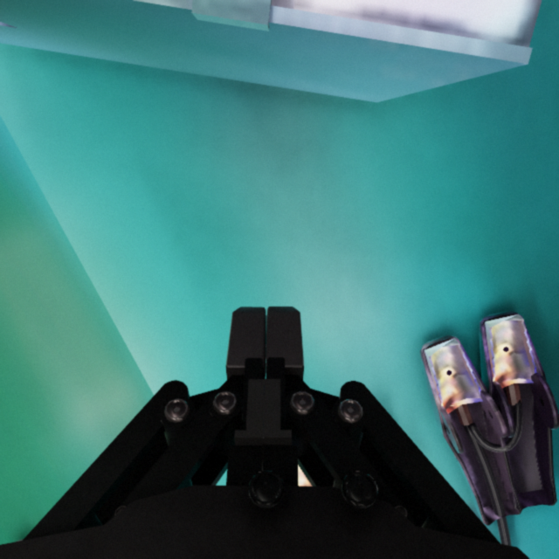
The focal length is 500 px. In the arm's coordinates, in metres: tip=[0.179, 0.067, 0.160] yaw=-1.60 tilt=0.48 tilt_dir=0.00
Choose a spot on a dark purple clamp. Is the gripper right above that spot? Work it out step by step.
Dark purple clamp: at (493, 419)
Where the gripper would land: (276, 226)
Gap right in the image ≈ 0.109 m
Gap up in the image ≈ -0.094 m
Image right, in the arm's axes = (cos(yaw), sin(yaw)) = (cos(-1.60), sin(-1.60)) = (-0.029, -1.000)
Image up, in the arm's axes = (-sin(yaw), cos(yaw)) = (1.000, -0.029)
Move = gap right × image right + gap up × image up = 0.109 × (-0.029, -1.000) + (-0.094) × (1.000, -0.029) = (-0.097, -0.106) m
New position = tip + move = (0.179, 0.067) + (-0.097, -0.106) = (0.082, -0.039) m
Length of the move = √((-0.097)² + (-0.106)²) = 0.144 m
Lined up (within 0.02 m)? 0.144 ≥ 0.02, so no
